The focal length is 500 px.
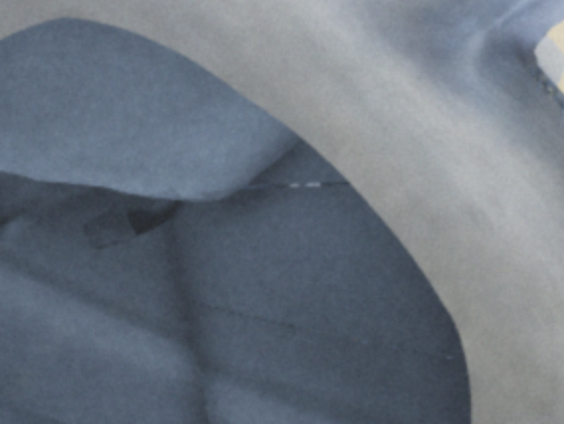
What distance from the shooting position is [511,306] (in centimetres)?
1.8

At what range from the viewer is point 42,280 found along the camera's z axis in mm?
77

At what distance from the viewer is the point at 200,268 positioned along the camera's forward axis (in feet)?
0.298

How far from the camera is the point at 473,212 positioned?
0.021 m

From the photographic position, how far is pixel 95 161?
7.3 centimetres

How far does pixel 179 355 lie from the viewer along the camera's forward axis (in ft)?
0.271

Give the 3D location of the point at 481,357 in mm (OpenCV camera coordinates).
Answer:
(7, 5, 16)

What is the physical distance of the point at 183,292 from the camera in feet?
0.301

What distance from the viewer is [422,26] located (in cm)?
3.3

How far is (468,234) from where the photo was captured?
0.064 feet

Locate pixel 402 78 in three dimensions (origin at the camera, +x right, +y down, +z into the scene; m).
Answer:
(0.007, -0.008, 0.028)
